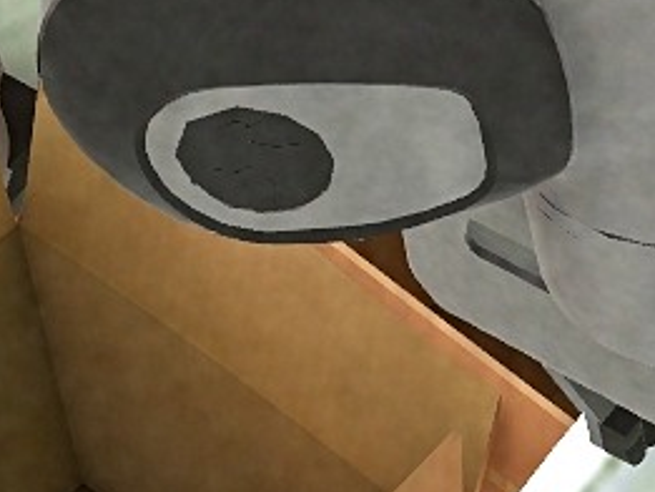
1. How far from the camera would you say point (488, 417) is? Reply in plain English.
The distance between the lens and point (488, 417) is 92 centimeters.
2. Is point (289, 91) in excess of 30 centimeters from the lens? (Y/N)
Y
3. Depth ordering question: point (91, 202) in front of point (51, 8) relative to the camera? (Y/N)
N
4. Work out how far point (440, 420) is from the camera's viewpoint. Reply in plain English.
Point (440, 420) lies at roughly 94 centimeters from the camera.
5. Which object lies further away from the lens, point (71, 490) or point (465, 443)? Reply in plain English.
Between point (465, 443) and point (71, 490), the one that lies farther from the camera is point (71, 490).
